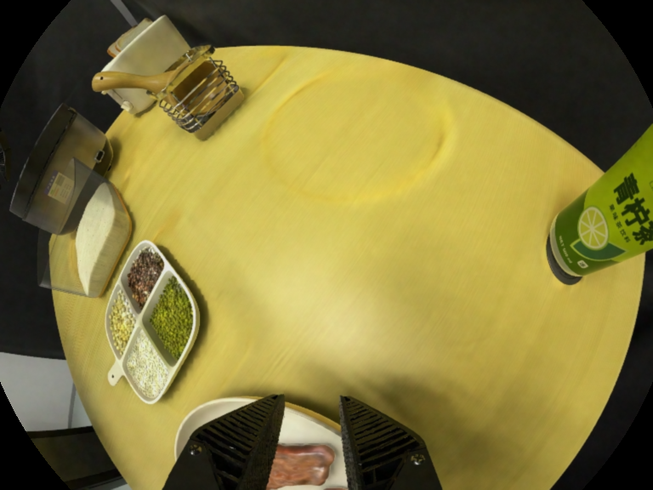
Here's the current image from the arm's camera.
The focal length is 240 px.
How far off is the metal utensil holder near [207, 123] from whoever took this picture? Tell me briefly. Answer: 0.279 meters.
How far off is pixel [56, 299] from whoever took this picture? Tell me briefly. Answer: 0.331 meters.
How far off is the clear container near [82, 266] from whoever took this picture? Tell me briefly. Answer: 0.212 meters.
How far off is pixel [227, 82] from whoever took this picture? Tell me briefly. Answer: 0.263 meters.
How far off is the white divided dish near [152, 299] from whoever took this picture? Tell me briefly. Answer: 0.217 meters.
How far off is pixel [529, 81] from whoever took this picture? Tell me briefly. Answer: 0.259 meters.
